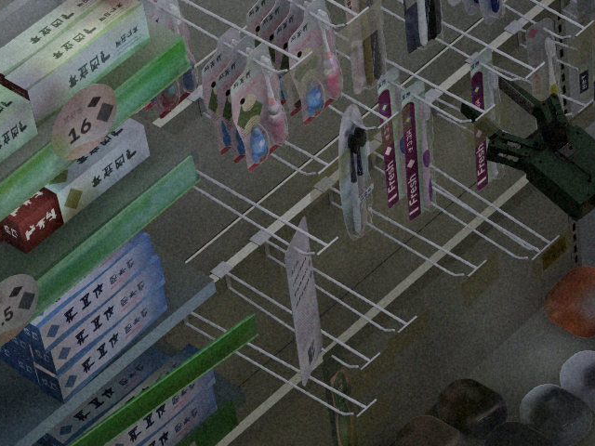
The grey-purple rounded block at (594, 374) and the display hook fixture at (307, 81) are 137 cm apart.
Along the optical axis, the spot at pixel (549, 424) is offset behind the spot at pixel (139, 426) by 83 cm.
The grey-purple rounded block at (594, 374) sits 441 cm from the camera.
